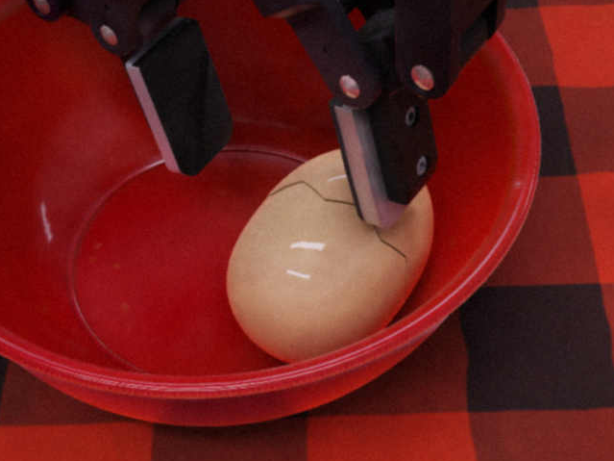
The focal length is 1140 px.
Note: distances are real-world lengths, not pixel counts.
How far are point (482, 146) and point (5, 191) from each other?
0.13 meters

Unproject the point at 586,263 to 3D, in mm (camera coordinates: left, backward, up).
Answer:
(-79, -322, -9)

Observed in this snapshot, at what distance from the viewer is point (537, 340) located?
1.000 feet

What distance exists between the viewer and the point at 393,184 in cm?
25.8

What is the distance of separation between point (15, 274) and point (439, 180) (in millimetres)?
120

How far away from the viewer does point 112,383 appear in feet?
0.76

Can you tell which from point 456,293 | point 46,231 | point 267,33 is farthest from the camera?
point 267,33

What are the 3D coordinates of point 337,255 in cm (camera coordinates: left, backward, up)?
(-0.7, -27.0, -0.6)

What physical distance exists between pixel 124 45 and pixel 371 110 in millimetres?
66

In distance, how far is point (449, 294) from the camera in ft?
0.80

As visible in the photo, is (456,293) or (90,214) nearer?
(456,293)

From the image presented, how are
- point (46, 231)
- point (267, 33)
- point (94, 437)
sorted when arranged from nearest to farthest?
1. point (94, 437)
2. point (46, 231)
3. point (267, 33)

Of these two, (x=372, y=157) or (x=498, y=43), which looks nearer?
(x=372, y=157)

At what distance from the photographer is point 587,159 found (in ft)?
1.14

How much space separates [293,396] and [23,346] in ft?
0.19

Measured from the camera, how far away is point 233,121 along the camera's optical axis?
0.35 m

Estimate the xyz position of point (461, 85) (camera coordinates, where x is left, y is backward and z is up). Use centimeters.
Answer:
(-4.2, -31.3, 4.0)

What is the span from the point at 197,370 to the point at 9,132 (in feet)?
0.29

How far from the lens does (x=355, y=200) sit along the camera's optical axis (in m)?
0.26

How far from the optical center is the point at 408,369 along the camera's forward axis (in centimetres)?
30.0

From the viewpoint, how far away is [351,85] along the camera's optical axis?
0.23 m

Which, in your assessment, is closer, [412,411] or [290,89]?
[412,411]

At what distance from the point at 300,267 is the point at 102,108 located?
108mm
